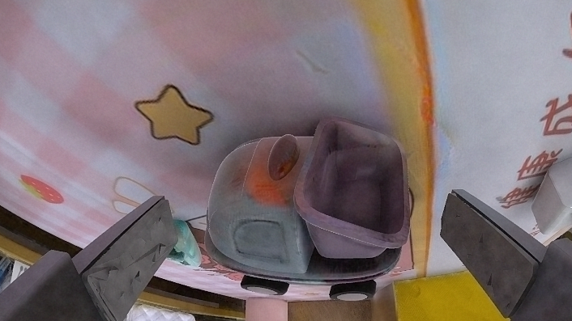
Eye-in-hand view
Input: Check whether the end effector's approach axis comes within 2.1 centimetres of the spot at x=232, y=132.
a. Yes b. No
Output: b. No
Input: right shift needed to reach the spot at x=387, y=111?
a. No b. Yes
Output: b. Yes
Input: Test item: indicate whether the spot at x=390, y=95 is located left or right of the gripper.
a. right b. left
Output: a. right
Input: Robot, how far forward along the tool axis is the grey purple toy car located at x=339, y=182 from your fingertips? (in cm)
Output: 1.3 centimetres.
